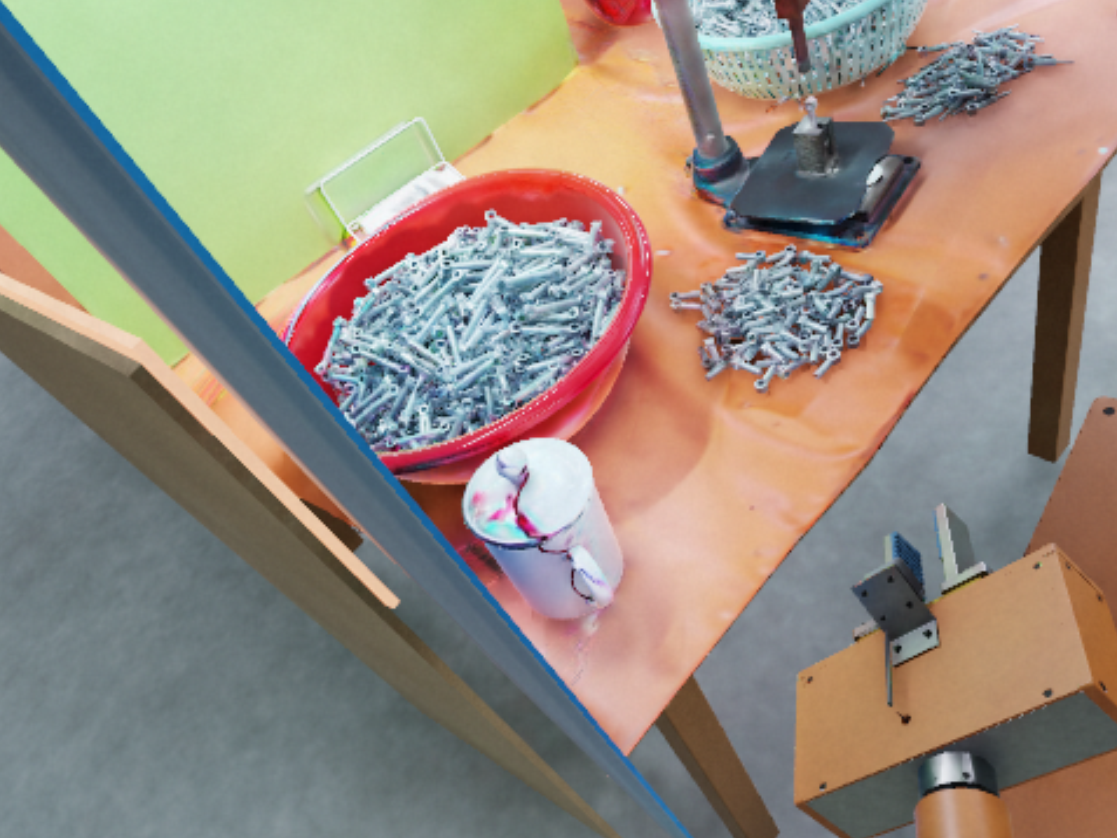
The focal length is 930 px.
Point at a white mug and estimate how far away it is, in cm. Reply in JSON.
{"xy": [539, 574], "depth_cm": 61.9}
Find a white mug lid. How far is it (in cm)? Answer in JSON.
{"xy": [537, 509], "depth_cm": 59.1}
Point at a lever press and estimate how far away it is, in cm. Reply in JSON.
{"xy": [823, 172], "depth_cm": 82.1}
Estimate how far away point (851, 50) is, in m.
0.895
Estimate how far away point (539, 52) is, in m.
1.078
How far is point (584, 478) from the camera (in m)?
0.605
